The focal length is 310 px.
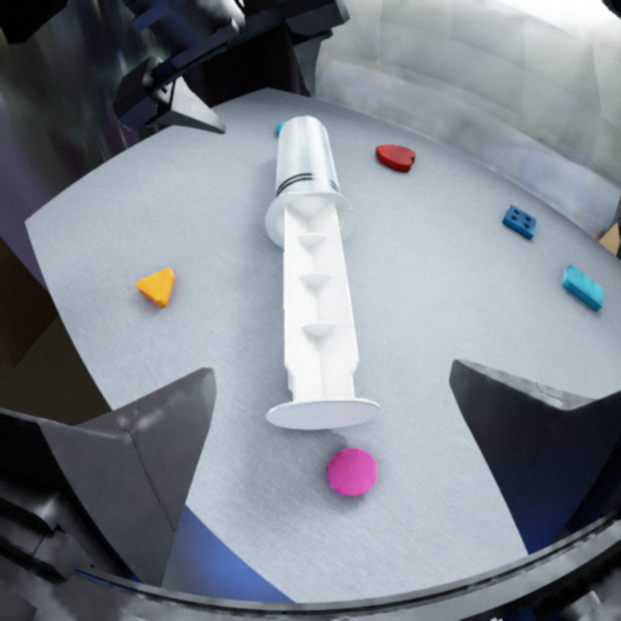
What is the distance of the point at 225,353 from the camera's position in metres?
0.258

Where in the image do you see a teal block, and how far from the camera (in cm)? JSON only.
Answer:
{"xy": [590, 291], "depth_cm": 28.6}

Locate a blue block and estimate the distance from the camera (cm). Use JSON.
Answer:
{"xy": [516, 220], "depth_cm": 35.3}

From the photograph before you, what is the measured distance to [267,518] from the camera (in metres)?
0.188

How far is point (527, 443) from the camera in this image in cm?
6.5

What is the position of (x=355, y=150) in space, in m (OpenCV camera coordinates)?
(0.070, -0.246, 0.440)

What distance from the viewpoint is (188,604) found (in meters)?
0.030

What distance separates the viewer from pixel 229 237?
1.090 feet

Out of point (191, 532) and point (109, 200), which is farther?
point (191, 532)

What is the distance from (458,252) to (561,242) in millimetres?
204

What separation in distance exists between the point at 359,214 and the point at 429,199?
10.8cm

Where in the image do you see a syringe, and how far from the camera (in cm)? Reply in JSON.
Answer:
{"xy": [309, 194], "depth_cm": 26.2}

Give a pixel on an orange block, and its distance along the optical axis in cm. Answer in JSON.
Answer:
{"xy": [164, 281], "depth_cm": 28.1}

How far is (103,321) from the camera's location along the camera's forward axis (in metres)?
0.272

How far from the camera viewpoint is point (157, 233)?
338 mm

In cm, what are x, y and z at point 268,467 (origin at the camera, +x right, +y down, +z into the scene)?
(-3.1, 11.4, 20.9)

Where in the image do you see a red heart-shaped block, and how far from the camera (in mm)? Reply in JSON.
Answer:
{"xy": [404, 160], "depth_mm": 405}

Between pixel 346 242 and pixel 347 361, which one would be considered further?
pixel 346 242

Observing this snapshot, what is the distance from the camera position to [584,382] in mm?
238

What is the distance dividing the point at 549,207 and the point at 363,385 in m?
0.450

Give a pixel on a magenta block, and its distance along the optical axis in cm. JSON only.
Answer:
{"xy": [343, 478], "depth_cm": 19.3}

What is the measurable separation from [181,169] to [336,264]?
0.329 meters

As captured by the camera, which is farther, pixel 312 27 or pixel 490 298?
pixel 490 298
